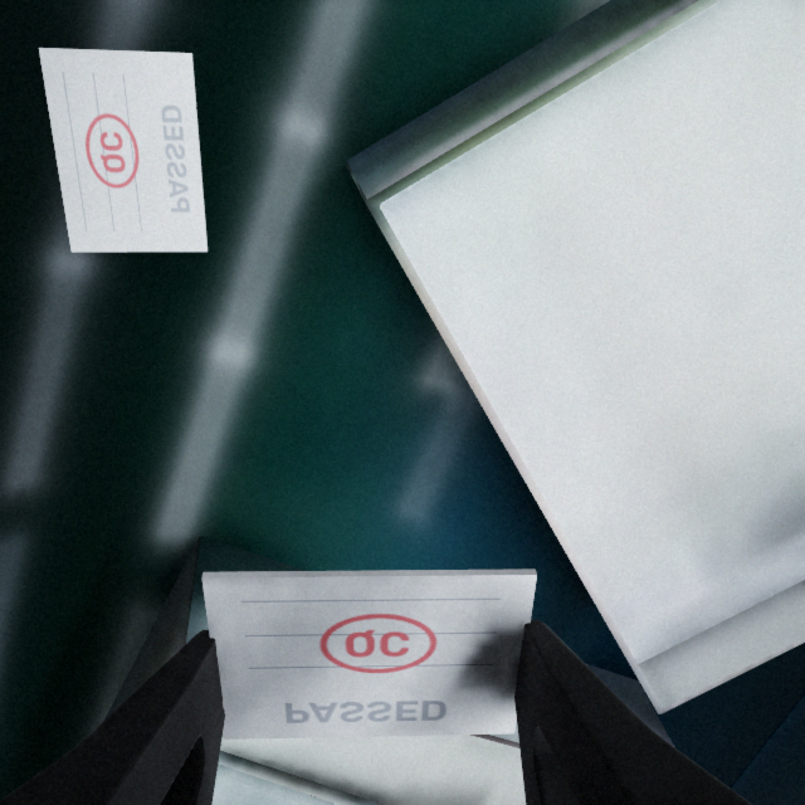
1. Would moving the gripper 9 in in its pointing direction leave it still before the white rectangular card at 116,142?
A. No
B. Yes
A
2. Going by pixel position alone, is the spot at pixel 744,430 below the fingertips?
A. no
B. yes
A
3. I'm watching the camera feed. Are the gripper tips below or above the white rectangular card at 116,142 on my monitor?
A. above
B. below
B
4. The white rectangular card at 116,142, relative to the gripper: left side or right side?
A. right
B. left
B
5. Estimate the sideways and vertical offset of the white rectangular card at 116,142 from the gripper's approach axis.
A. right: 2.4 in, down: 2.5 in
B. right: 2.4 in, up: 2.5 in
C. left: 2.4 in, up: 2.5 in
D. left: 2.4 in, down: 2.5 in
C
